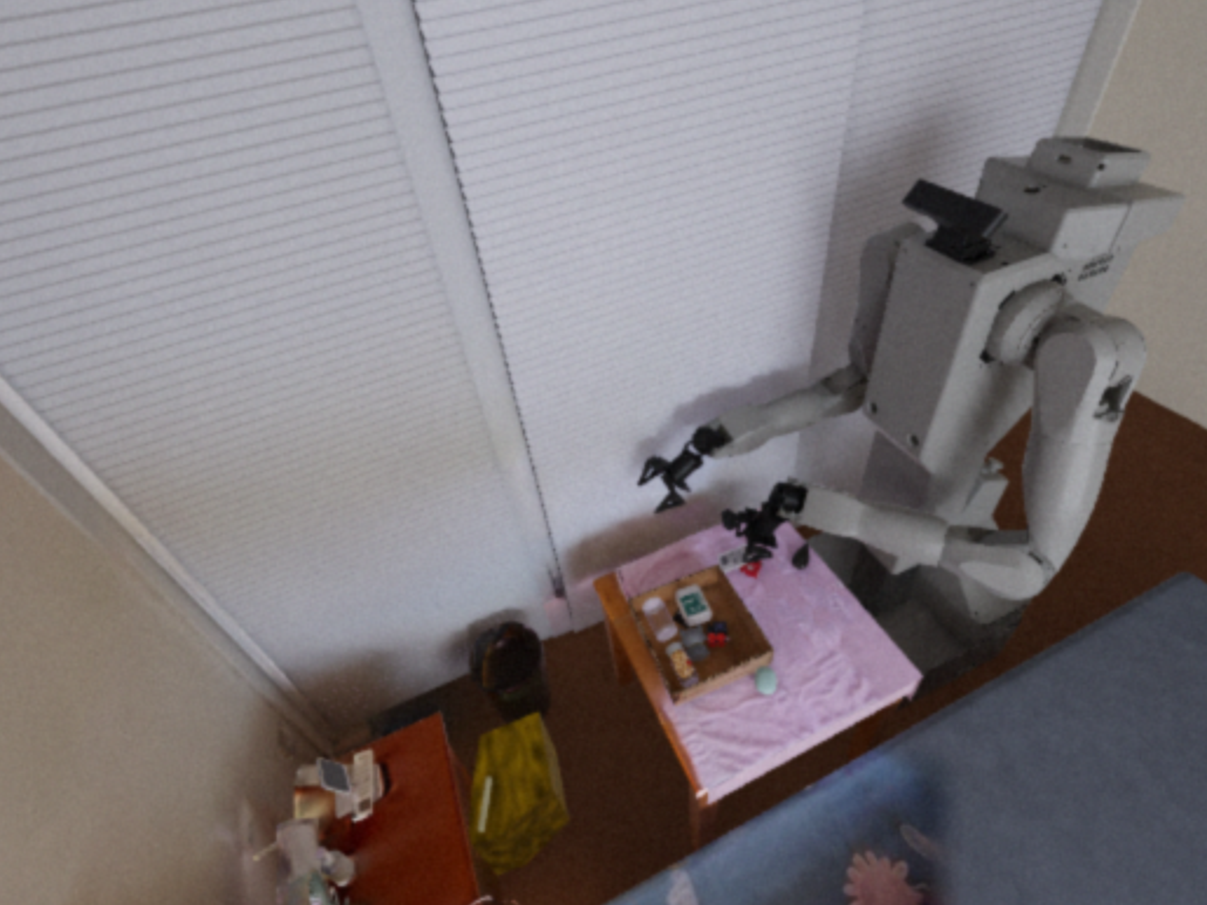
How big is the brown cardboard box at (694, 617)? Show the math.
Physical span ≈ 26.2 cm
Edge pixels: (675, 579), (727, 684)
Span in pixels = √((727 - 675)² + (684 - 579)²) = 117 px
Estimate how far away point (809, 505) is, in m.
1.307
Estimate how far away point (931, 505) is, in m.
1.373
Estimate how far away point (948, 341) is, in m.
1.070
